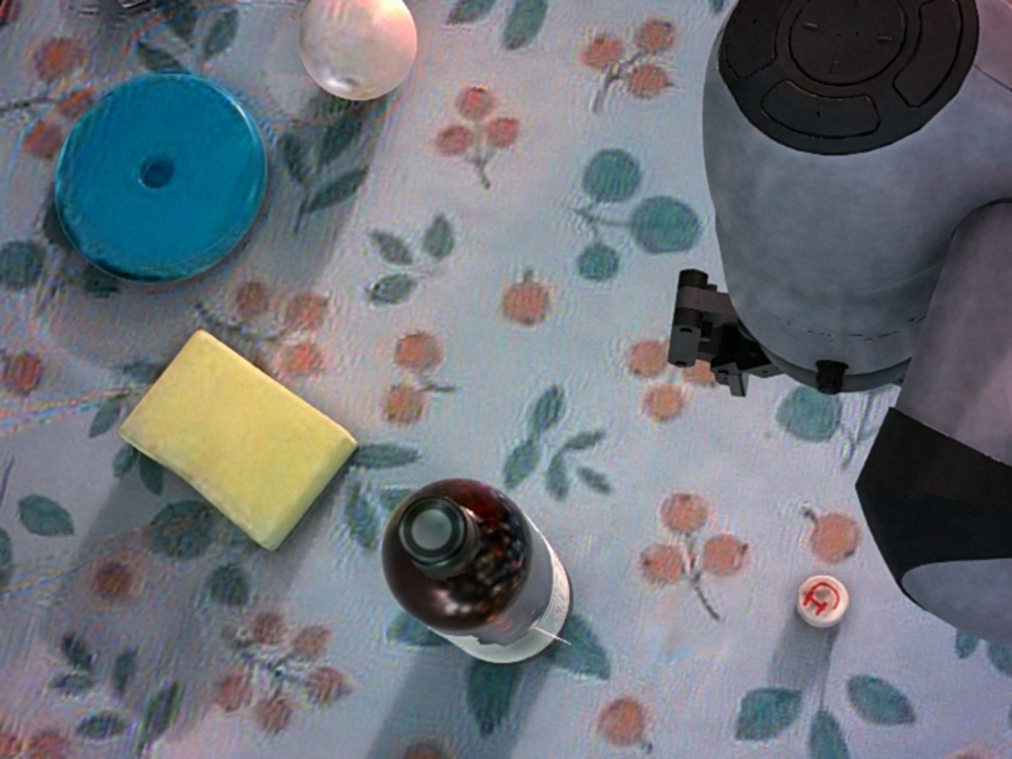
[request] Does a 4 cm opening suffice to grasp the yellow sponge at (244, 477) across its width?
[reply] No
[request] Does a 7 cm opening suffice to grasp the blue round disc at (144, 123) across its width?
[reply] No
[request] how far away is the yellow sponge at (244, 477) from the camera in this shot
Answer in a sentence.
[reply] The range from the camera to the yellow sponge at (244, 477) is 87.3 cm.
